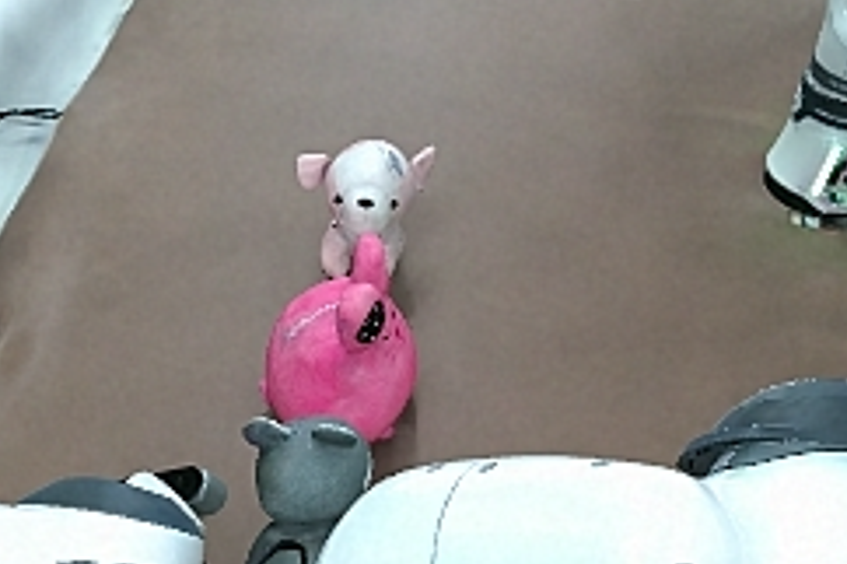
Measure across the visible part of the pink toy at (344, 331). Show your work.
Physical size ≈ 14.3 cm
Edges: (280, 315), (416, 349)
Apparent size = √((416 - 280)² + (349 - 315)²) = 140 px
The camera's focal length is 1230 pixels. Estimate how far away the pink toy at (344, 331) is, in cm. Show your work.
Distance from the camera = focal length · physical size / apparent size = 1230 · 14.3 / 140 = 125.6 cm
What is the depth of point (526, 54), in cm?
191.1
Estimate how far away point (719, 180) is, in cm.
170.9
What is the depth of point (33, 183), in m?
1.544
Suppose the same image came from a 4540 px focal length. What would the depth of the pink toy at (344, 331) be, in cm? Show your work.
Distance from the camera = focal length · physical size / apparent size = 4540 · 14.3 / 140 = 463.7 cm
